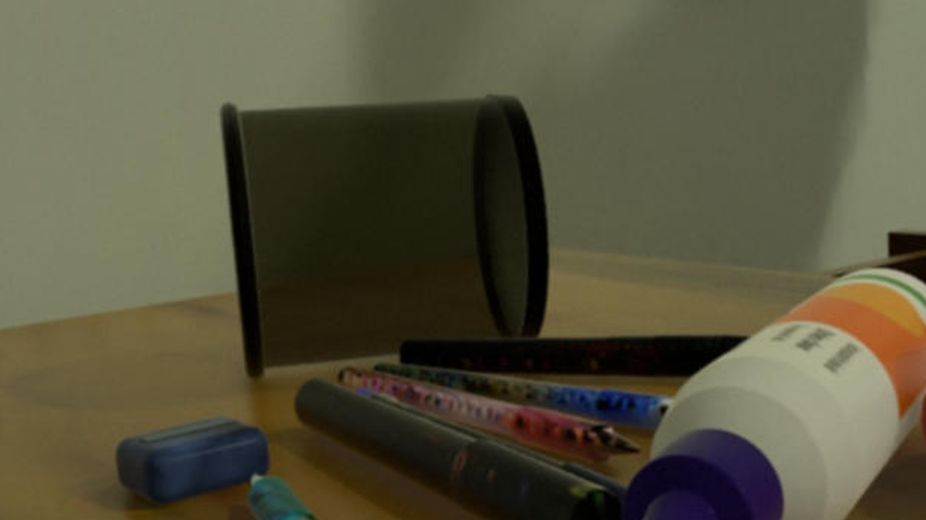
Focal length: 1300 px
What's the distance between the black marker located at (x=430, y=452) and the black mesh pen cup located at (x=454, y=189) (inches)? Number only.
5
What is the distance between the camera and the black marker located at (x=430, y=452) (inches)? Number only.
11
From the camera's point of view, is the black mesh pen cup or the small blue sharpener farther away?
black mesh pen cup
